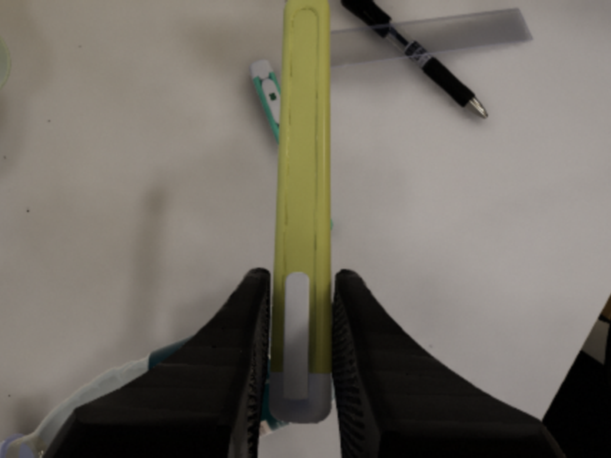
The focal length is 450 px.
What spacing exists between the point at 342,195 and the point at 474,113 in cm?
10.6

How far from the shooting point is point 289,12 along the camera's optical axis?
0.139 meters

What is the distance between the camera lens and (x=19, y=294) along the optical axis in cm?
26.9

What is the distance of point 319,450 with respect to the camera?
0.834 ft

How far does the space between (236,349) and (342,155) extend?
0.775 ft

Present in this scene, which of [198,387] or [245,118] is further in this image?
[245,118]

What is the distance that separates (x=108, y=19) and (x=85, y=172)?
11.7cm

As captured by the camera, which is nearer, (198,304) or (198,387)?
(198,387)

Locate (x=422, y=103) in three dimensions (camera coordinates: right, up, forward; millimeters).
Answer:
(80, 86, 313)

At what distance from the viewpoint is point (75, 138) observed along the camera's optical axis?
296 millimetres

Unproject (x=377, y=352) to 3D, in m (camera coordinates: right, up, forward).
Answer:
(0.012, -0.021, 0.077)

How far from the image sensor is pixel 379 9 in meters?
0.317

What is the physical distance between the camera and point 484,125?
31.0 cm

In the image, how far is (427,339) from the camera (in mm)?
272

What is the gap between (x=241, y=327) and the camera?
8.7 centimetres

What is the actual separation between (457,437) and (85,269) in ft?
0.886

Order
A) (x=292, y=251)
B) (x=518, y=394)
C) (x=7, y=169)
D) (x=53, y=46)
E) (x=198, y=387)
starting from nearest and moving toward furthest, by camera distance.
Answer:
(x=198, y=387), (x=292, y=251), (x=518, y=394), (x=7, y=169), (x=53, y=46)

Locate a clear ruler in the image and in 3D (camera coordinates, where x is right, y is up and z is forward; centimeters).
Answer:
[488,27], at (12.9, 14.2, 32.3)

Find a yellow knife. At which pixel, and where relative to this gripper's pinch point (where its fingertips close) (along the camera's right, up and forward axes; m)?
(308,123), offset (0.002, 0.048, 0.003)
